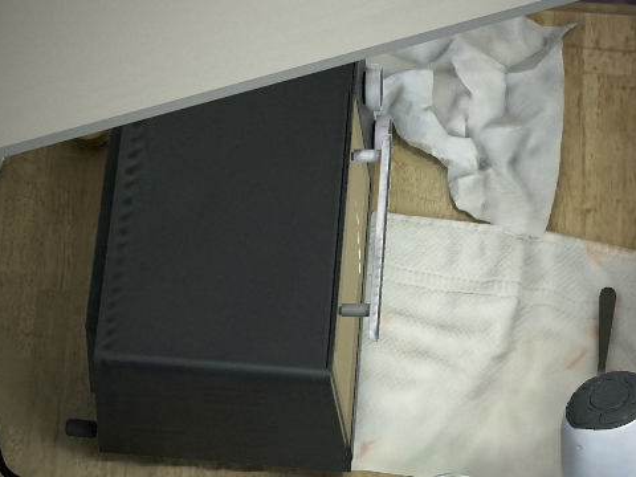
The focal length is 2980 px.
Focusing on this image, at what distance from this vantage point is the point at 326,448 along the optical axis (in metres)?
2.634

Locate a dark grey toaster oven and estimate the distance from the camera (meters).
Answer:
(236, 244), 2.577 meters

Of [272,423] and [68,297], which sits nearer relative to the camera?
[272,423]

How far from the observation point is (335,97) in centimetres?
265.4

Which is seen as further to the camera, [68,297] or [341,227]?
[68,297]

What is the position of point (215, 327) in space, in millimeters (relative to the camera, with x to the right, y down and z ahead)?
(-87, 76, 2537)

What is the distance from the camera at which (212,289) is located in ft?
8.382

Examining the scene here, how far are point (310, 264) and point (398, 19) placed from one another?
1.355 meters

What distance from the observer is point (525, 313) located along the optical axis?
2783 mm

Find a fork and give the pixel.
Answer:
[608, 300]

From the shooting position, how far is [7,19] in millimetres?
1229

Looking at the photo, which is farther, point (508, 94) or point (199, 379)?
point (508, 94)

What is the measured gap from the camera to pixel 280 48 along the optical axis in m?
1.212

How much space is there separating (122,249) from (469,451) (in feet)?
1.260

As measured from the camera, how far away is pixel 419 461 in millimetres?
2705

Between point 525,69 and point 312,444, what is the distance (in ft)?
1.534

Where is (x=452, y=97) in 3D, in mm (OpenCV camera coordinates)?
(129, -136, 2863)

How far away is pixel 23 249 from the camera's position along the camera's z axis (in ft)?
9.211

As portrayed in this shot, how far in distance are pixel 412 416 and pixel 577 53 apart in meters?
0.435
